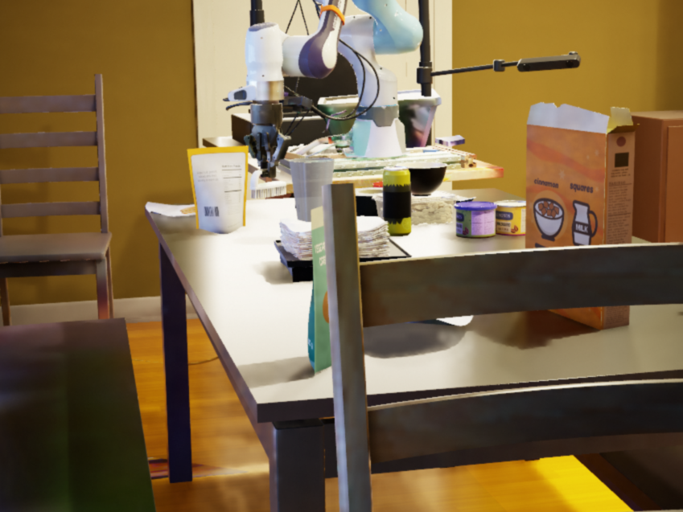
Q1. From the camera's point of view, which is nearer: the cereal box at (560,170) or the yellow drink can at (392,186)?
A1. the cereal box

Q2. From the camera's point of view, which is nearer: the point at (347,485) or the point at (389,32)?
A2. the point at (347,485)

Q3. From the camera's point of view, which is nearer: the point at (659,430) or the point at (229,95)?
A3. the point at (659,430)

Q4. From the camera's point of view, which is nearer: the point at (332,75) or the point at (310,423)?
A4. the point at (310,423)

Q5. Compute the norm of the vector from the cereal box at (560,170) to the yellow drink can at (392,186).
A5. approx. 2.5 feet

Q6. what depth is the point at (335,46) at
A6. approx. 9.2 feet

